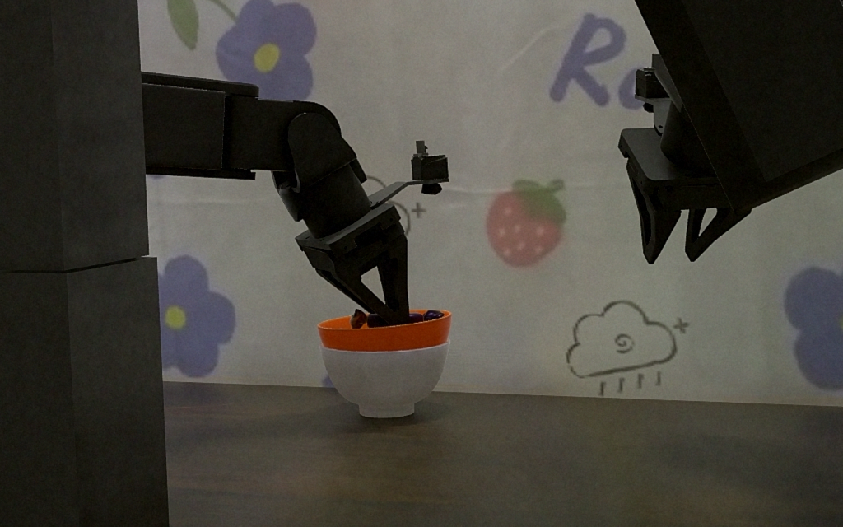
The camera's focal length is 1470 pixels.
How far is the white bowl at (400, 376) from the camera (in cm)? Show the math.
True size ≈ 9.4 cm
Opposite edges: (331, 380), (440, 376)
Size in the image = √((440 − 331)² + (380 − 376)²) = 109 px
Depth = focal length × true size ÷ size in the image = 1470 × 9.4 ÷ 109 = 126.8 cm
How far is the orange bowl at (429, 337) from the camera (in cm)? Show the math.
True size ≈ 11.1 cm
Opposite edges: (320, 336), (450, 327)
Size in the image = √((450 − 320)² + (336 − 327)²) = 130 px
Depth = focal length × true size ÷ size in the image = 1470 × 11.1 ÷ 130 = 125.5 cm
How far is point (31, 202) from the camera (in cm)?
62.6
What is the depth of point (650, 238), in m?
1.115
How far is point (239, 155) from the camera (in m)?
1.172
